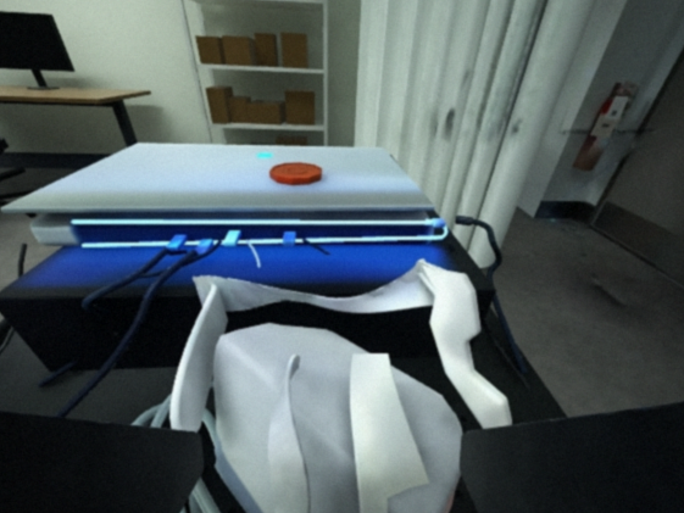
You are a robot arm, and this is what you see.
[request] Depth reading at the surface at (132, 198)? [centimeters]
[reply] 29.2
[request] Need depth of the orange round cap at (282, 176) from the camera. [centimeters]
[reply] 33.6
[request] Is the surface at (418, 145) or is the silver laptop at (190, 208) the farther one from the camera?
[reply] surface at (418, 145)
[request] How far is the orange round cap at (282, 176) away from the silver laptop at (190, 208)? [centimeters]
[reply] 10.4
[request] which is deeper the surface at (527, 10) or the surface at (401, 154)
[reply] surface at (401, 154)
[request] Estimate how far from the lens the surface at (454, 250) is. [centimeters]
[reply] 31.6
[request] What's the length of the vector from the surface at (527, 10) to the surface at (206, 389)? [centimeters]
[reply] 155.1
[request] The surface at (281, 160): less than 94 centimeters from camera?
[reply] yep
